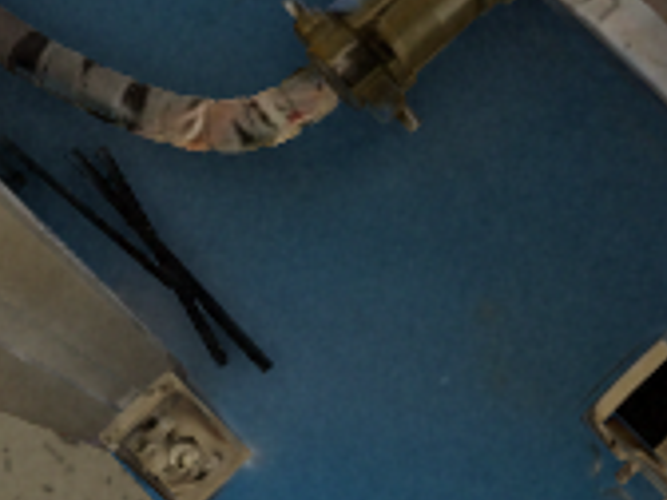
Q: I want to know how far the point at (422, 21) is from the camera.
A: That's 459 mm.
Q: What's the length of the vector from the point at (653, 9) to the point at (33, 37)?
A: My estimate is 218 mm.
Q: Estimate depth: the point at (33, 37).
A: I'd say 513 mm.
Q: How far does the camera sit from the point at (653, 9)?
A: Approximately 510 mm.
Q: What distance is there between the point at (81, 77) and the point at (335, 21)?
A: I get 94 mm.
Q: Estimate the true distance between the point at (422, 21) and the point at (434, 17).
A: It comes to 4 mm.
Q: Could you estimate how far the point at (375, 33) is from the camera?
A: About 454 mm from the camera.
